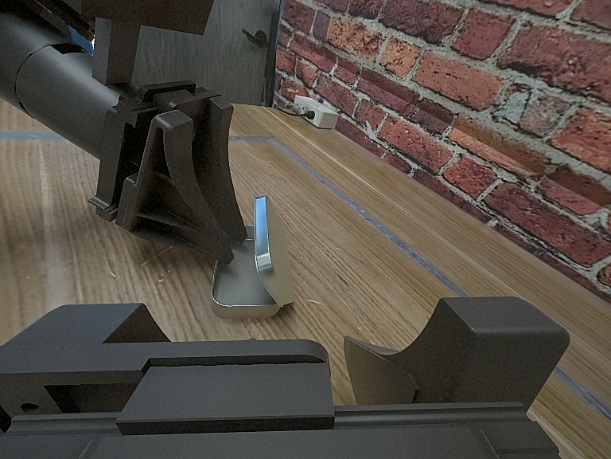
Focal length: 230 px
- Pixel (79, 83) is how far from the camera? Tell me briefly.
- About 133 millimeters from the camera.
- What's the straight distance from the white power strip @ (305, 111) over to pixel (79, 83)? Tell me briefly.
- Estimated: 622 millimeters.
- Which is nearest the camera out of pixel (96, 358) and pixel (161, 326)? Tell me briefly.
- The closer one is pixel (96, 358).
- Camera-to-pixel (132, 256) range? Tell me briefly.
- Depth: 205 millimeters.
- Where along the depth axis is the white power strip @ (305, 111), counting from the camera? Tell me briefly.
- The camera is 679 millimeters from the white power strip @ (305, 111).
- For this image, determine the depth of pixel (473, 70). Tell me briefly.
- It's about 428 millimeters away.
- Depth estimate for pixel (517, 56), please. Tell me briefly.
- 380 millimeters.
